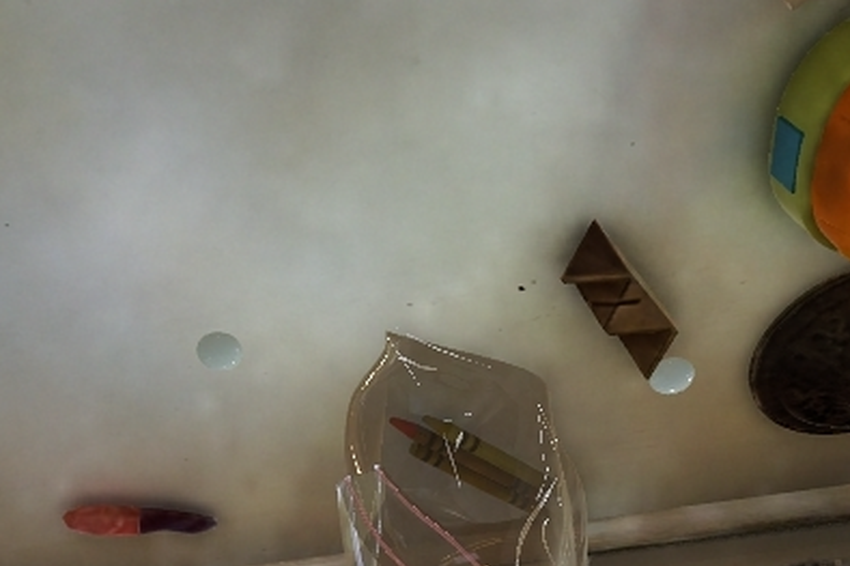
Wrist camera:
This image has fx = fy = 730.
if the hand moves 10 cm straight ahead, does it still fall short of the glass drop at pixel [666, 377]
yes

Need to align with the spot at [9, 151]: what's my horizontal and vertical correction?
13 cm to the left, 0 cm up

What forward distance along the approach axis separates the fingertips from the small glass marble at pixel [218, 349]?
21 cm

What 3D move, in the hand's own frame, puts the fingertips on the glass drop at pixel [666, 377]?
12 cm to the right, 9 cm down, 21 cm forward

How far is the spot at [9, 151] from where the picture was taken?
25 cm

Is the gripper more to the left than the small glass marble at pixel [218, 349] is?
no

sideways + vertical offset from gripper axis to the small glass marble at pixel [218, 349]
6 cm to the left, 8 cm down

